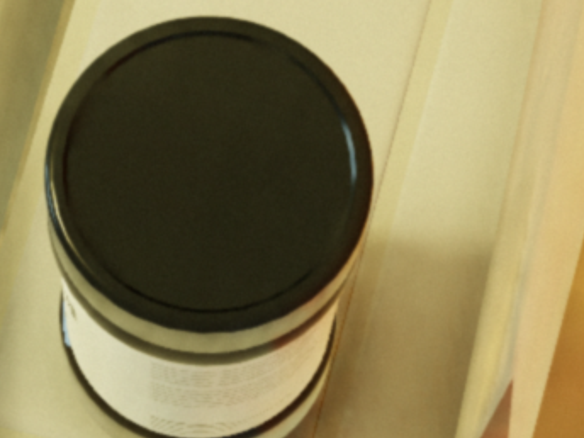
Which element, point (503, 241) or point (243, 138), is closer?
point (243, 138)

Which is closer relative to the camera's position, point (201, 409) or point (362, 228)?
point (362, 228)

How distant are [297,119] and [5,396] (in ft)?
0.383

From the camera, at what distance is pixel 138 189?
0.439 metres

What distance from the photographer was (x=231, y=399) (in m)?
0.487

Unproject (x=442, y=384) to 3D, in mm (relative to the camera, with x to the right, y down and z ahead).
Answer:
(26, 28, 543)

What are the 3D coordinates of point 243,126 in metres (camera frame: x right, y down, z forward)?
(-0.007, -0.013, 0.442)

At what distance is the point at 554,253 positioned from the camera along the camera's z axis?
40.6cm

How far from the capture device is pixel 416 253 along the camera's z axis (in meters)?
0.549

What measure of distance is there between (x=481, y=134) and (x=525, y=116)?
2.0 cm

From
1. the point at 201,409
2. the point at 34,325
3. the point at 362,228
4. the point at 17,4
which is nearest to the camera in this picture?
the point at 362,228

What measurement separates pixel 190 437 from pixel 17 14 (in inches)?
5.57

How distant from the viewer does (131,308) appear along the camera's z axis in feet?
1.426

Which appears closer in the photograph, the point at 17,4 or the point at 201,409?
the point at 201,409

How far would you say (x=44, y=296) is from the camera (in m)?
0.544

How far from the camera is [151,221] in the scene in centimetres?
43.8

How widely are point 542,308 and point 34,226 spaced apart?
0.161 meters

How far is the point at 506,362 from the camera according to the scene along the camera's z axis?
451 mm

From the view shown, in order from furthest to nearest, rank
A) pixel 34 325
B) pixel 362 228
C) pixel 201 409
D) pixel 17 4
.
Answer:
pixel 17 4 → pixel 34 325 → pixel 201 409 → pixel 362 228

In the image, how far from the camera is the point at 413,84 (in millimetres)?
557

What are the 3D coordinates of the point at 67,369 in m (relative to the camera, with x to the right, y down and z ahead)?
(-0.037, 0.025, 0.531)

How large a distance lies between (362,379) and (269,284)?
109mm

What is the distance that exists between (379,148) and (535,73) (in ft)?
0.113
